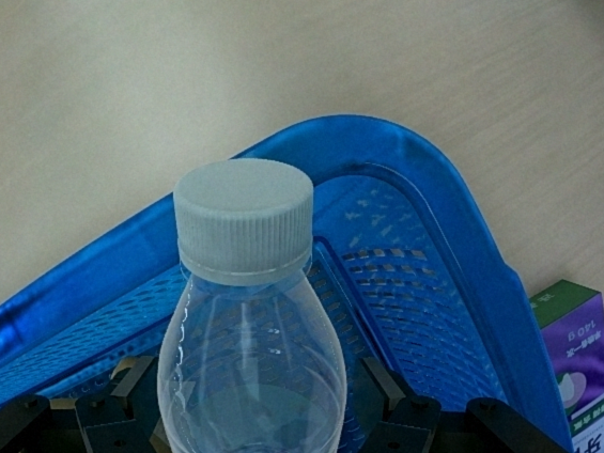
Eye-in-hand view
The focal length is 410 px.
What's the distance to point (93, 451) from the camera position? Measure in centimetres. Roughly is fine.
approx. 6 centimetres
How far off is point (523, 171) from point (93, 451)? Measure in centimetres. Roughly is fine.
approx. 24 centimetres
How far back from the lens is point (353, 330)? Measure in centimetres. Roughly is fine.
approx. 22 centimetres
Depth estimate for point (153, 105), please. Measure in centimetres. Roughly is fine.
approx. 21 centimetres
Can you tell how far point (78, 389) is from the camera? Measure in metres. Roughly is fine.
approx. 0.22 metres
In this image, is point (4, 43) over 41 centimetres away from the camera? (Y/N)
N
